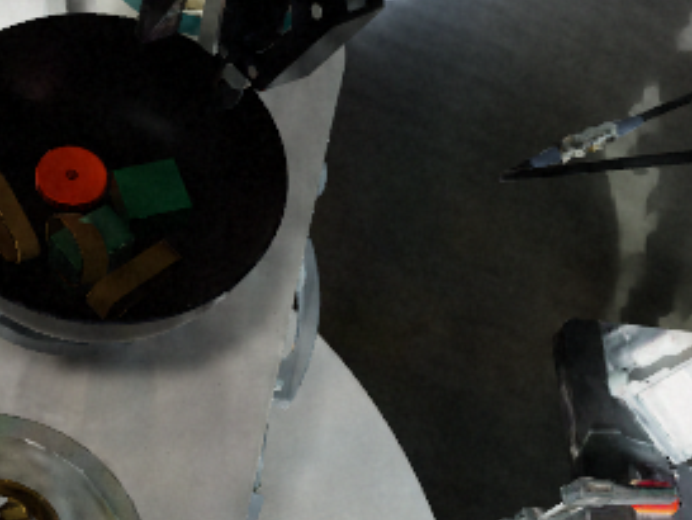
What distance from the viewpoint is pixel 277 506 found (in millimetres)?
963

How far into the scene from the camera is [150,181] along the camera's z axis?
50.3 centimetres

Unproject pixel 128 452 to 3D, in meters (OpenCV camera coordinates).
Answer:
(-0.105, 0.093, 0.486)

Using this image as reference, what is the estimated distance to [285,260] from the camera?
566 millimetres

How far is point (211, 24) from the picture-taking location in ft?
1.283

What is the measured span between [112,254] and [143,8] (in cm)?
11.4

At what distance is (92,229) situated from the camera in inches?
18.51

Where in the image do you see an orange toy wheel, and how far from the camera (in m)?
[62, 168], 0.510 m

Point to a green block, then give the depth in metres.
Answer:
(150, 206), 0.496 metres

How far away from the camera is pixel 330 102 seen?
63.2cm

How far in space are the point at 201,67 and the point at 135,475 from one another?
0.204 m

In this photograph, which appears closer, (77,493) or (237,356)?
(77,493)

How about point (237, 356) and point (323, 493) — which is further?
point (323, 493)

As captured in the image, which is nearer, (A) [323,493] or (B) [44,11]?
(B) [44,11]

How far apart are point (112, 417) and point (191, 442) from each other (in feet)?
0.133

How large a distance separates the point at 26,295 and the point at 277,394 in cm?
21.5

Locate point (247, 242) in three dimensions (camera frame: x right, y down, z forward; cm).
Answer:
(-4.9, -0.9, 49.7)

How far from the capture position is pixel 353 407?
3.405ft

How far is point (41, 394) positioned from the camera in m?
0.487
